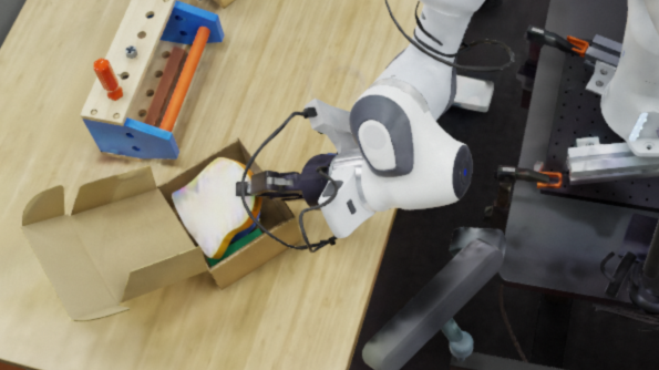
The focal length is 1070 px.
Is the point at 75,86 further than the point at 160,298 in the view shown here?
Yes

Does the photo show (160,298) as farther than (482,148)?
No

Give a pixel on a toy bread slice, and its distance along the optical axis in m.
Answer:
(226, 215), 1.560 m

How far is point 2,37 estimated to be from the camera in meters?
2.130

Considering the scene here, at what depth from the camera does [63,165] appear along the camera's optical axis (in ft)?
5.707

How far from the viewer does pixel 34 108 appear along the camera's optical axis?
5.915 ft

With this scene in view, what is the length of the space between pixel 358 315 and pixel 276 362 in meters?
0.137

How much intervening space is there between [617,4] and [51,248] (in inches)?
41.59

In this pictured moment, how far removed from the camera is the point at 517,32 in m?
2.789

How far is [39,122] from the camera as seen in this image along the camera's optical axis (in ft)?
5.863

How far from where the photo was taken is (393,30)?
5.914 feet

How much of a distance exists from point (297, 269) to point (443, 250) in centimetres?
95.6

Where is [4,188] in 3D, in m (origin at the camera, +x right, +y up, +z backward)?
(-0.524, -0.006, -1.729)

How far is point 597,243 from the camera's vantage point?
5.475 ft

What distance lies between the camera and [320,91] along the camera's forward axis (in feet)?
5.766

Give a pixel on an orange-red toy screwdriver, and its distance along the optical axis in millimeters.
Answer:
(102,69), 1573 millimeters

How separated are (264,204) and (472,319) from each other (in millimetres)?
904

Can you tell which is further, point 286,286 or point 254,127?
point 254,127

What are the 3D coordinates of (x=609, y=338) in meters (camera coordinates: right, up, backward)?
(0.613, -0.336, -2.352)
